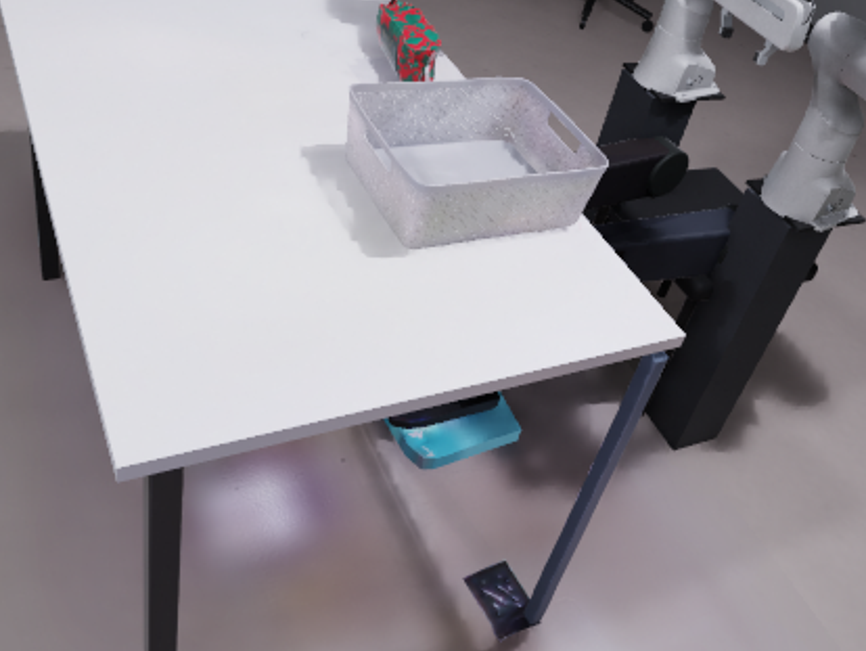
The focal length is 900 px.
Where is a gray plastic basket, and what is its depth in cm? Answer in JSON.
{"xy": [459, 191], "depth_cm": 127.9}
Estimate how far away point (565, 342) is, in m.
1.248
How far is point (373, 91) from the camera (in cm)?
143.1
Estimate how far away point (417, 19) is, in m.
1.738
